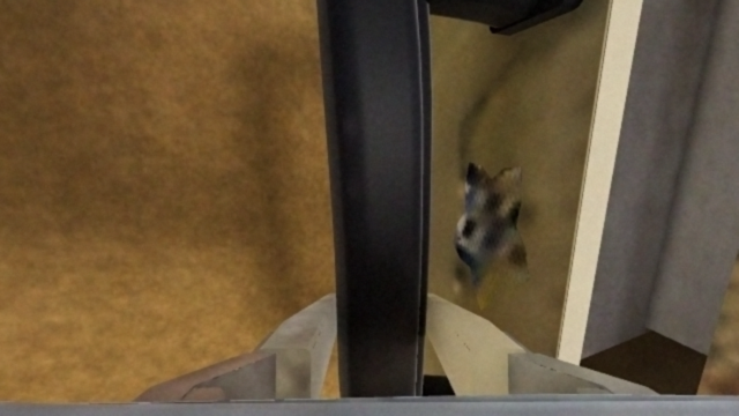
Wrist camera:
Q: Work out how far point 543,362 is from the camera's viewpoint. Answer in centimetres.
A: 6.4
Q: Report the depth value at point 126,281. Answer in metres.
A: 0.212
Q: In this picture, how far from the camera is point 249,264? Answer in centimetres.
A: 24.1
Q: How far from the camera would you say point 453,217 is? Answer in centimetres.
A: 17.4
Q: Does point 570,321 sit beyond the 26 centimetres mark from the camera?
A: no
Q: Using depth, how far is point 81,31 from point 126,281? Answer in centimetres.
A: 16.3
